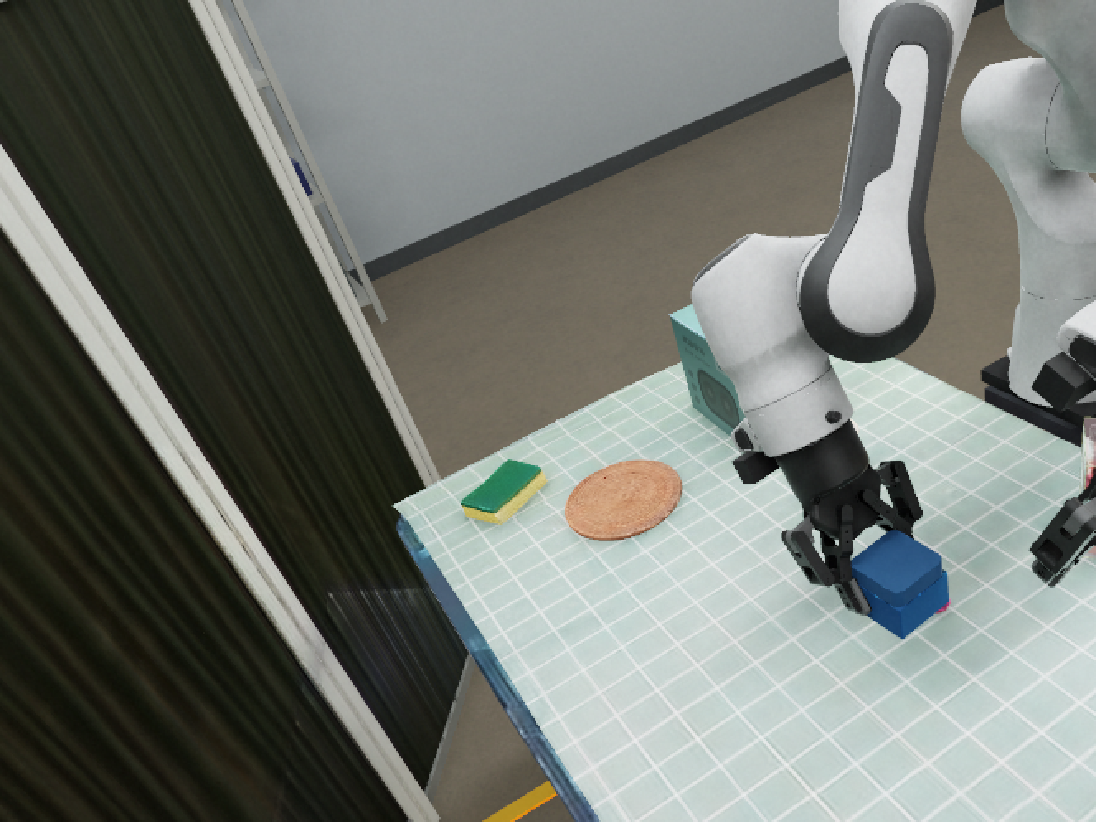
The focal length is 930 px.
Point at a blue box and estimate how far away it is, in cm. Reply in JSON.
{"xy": [918, 586], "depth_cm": 81.2}
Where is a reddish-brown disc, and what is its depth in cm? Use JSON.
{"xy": [601, 512], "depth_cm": 119.5}
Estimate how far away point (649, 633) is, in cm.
101.8
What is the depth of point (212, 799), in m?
1.250
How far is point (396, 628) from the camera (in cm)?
173.3
